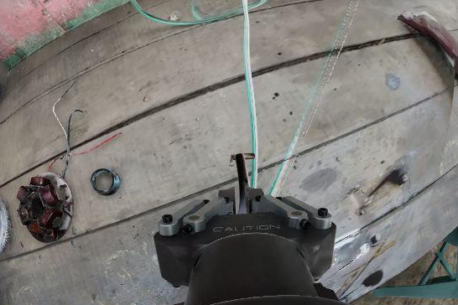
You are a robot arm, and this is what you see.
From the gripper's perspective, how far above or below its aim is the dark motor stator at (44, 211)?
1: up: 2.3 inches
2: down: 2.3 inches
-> 2
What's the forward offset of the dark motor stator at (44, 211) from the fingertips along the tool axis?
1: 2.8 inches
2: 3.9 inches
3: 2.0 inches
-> 3
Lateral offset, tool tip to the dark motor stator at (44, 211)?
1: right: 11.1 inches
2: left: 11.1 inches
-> 2
